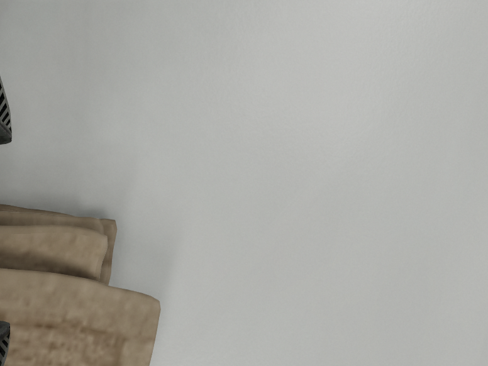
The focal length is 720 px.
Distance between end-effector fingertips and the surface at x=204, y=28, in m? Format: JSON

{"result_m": 0.159}

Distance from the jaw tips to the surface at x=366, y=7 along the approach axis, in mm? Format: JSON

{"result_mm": 186}

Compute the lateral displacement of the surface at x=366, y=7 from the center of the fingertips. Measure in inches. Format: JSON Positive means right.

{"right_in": 4.2}

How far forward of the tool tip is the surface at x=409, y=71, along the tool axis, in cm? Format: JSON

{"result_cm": 21.5}

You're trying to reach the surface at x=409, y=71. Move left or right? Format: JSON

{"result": "right"}

